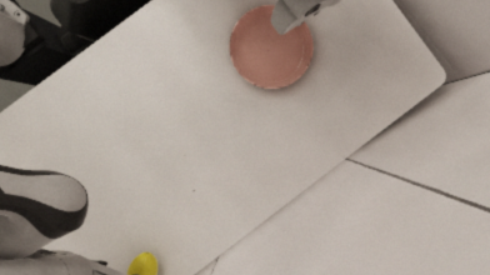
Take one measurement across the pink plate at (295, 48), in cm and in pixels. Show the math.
Actual span ~ 19.5 cm
Edges: (233, 28), (307, 68)
Apparent span = sqrt((307 - 233)**2 + (68 - 28)**2) = 84 px
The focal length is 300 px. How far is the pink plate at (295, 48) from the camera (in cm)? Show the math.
Depth = focal length * actual span / apparent span = 300 * 19.5 / 84 = 69.6 cm
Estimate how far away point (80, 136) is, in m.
0.707
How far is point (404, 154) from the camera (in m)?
0.510
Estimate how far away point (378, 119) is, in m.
0.729
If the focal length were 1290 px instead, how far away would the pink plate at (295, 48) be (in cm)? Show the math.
Depth = focal length * actual span / apparent span = 1290 * 19.5 / 84 = 299.5 cm
